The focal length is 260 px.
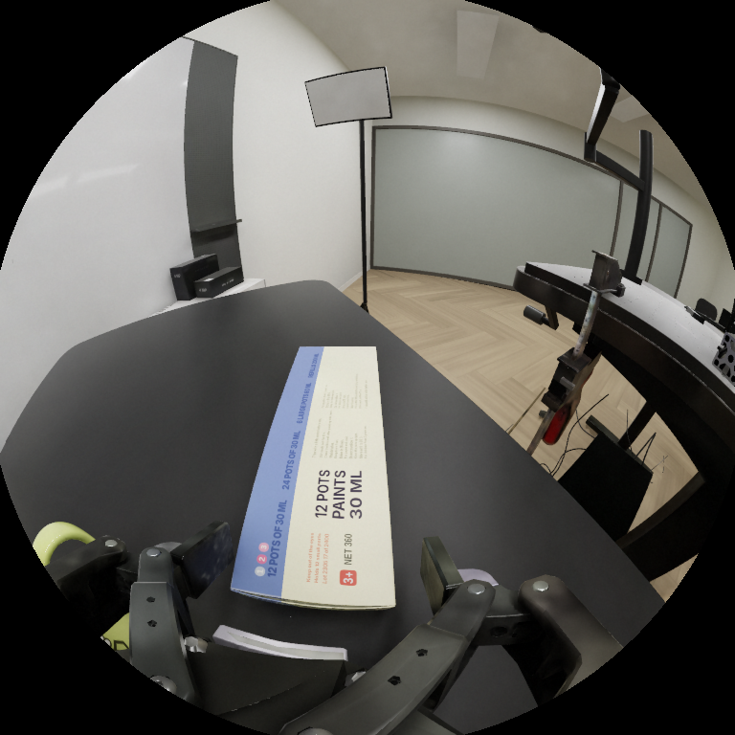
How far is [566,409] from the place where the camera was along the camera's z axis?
23.8 centimetres

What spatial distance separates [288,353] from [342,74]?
1.015 metres

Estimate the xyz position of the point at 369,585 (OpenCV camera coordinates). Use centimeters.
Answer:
(0.1, 9.1, 8.3)

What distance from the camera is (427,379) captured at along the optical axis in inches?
10.81

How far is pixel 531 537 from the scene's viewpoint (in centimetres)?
12.8

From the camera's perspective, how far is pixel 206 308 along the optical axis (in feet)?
1.465

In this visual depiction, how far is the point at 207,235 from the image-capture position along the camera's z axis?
946 millimetres

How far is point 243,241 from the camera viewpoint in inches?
47.33

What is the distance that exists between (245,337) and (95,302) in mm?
773

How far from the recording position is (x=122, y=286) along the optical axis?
1.996ft

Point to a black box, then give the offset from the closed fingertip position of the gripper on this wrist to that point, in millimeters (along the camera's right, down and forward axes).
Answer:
[220, 283], offset (-552, -408, 769)

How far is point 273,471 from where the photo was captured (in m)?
0.131

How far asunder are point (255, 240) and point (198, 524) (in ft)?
5.003

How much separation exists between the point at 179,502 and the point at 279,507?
0.345 ft

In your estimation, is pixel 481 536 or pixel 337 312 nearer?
pixel 481 536

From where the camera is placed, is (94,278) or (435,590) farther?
(94,278)

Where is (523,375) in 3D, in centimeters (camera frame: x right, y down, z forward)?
(106.5, 5.6, 157.6)

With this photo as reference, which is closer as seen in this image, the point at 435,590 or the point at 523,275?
the point at 435,590
